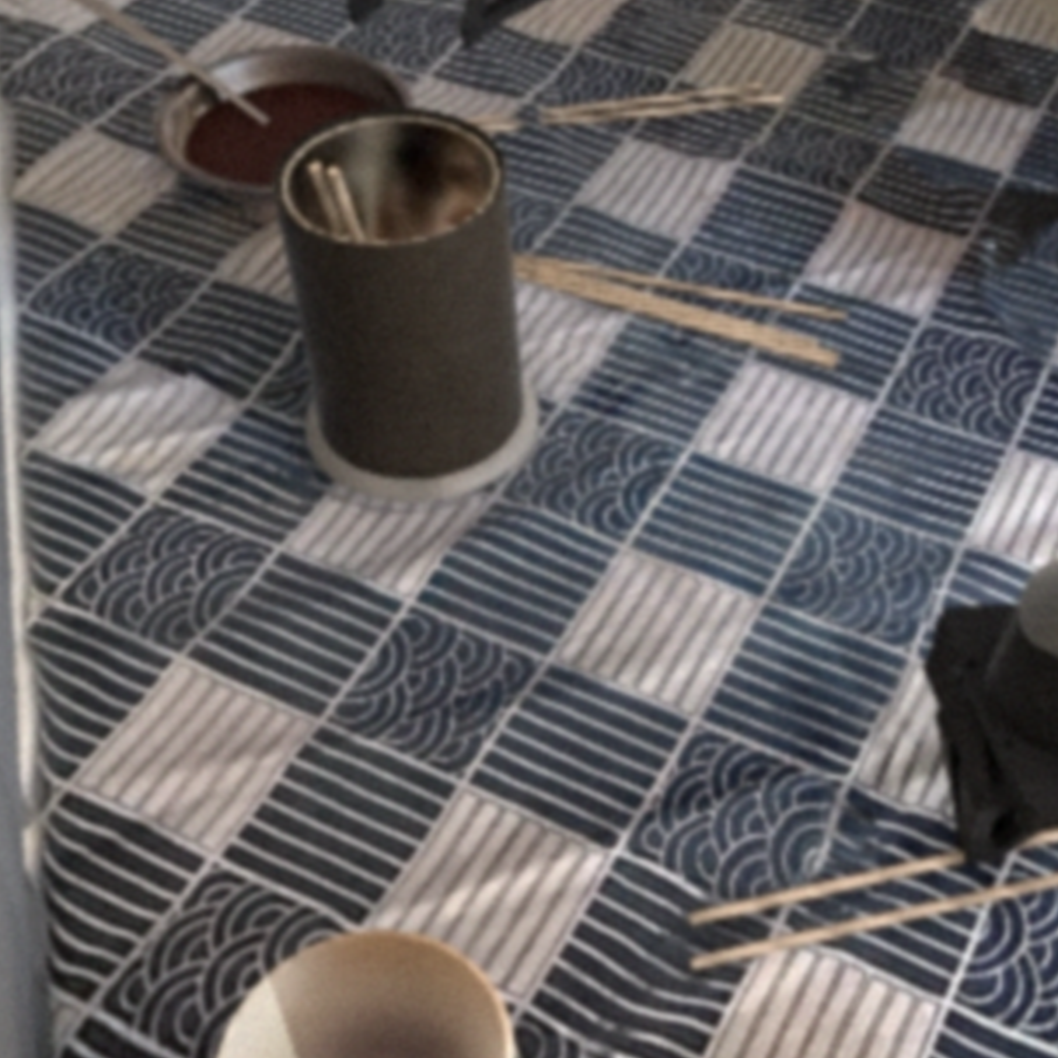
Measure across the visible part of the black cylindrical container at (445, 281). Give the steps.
Real span ≈ 19.9 cm
Edges: (380, 108), (432, 502)
Apparent span = sqrt((432 - 380)^2 + (502 - 108)^2) = 397 px
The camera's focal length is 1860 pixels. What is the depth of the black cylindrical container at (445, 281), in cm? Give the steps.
Depth = focal length * real span / apparent span = 1860 * 19.9 / 397 = 93.2 cm
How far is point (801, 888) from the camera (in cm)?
77.6
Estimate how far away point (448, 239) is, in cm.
84.6
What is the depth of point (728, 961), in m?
0.754
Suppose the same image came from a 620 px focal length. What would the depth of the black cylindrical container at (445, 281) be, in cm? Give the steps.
Depth = focal length * real span / apparent span = 620 * 19.9 / 397 = 31.1 cm
